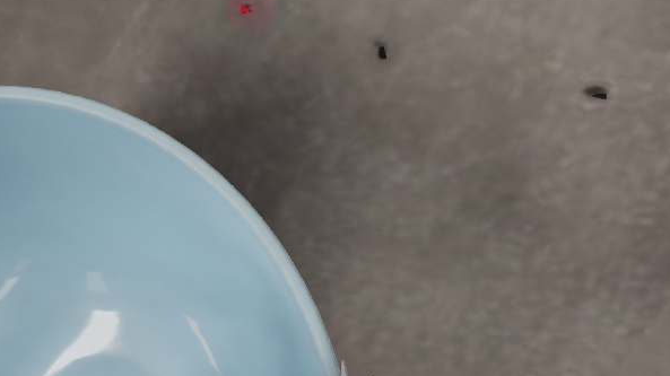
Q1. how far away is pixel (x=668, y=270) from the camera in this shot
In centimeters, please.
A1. 19.4

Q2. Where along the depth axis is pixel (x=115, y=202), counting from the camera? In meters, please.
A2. 0.160

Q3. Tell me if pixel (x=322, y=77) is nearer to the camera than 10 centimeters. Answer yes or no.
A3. no

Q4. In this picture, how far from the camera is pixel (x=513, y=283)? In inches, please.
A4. 7.8

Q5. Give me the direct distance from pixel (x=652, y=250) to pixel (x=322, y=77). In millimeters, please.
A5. 87

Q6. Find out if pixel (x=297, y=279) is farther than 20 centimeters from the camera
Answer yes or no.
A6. no

